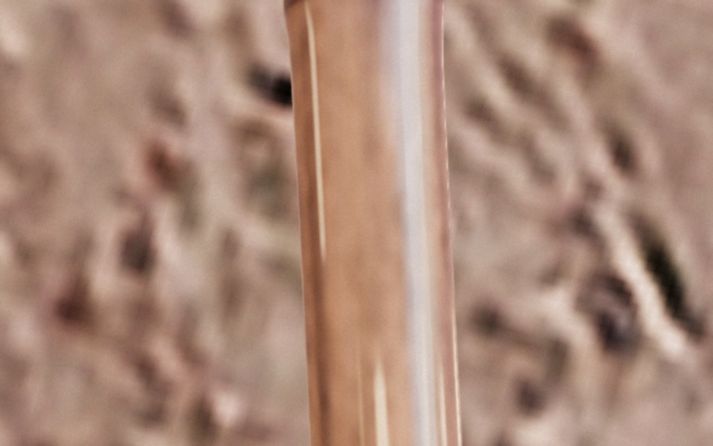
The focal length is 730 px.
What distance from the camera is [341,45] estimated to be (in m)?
0.091

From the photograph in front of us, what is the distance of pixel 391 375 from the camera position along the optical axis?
0.293ft

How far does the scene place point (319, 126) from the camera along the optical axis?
92 mm

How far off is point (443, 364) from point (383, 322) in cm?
1.0

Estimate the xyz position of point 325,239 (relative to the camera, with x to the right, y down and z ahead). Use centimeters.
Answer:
(-0.4, 0.2, 9.2)

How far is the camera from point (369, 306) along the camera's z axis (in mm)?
89

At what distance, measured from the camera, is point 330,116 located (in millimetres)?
91

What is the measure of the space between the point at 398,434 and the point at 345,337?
0.013m

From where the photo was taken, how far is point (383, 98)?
90mm

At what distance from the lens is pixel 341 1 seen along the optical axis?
9.0cm

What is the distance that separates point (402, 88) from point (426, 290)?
0.025 m

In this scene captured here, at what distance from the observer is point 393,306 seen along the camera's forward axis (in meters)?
0.089

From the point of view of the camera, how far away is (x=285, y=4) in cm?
9.7

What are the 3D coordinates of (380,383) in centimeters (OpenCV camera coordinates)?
(0.3, 2.0, 8.9)

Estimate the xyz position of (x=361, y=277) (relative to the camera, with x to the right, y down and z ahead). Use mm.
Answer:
(1, 7, 90)

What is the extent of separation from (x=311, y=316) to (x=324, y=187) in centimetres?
1.7

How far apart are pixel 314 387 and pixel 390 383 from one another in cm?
1.1
